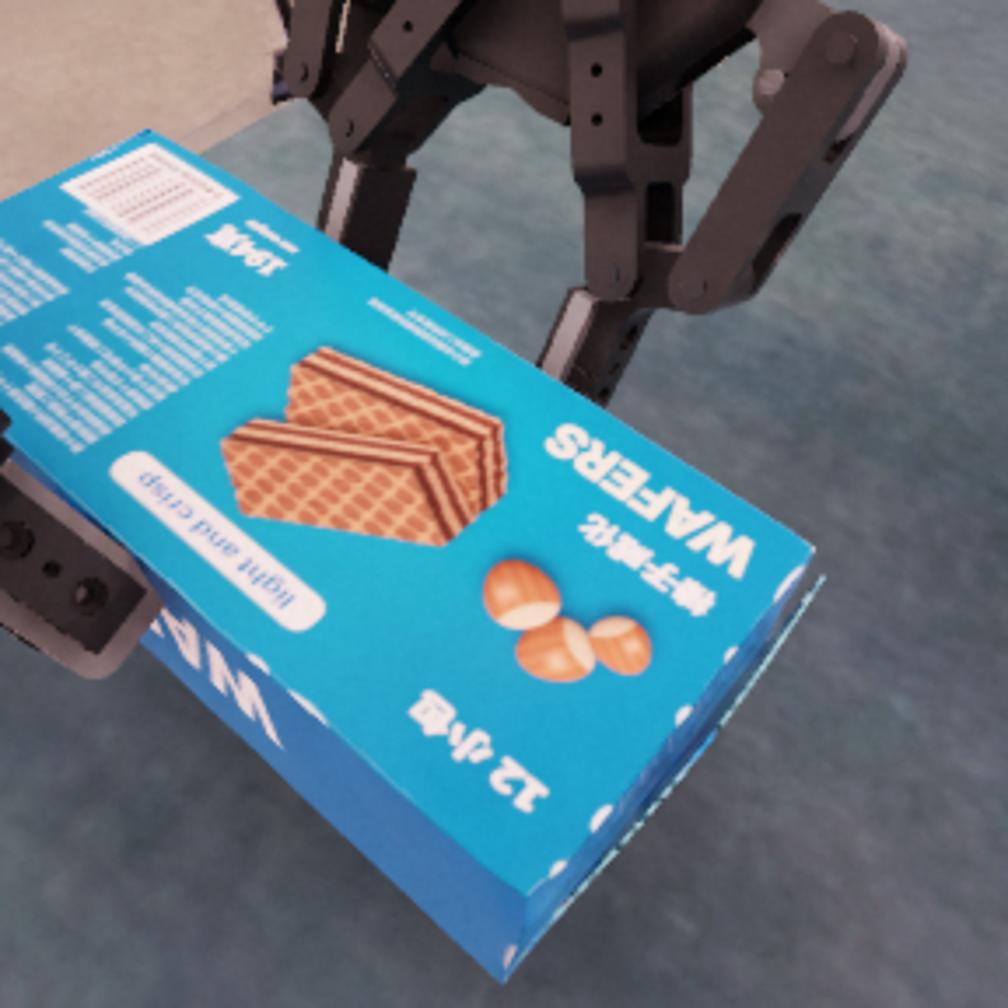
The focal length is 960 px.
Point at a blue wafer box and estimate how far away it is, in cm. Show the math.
Pixel: (225, 355)
Endpoints: (154, 651), (461, 321)
Span in the image = √((461 - 154)² + (651 - 321)²) = 451 px
Real span ≈ 9.8 cm
Depth = focal length × real span / span in the image = 960 × 9.8 / 451 = 20.9 cm
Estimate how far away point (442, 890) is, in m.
0.167
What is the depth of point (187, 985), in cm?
24.4
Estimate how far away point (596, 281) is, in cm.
20.4
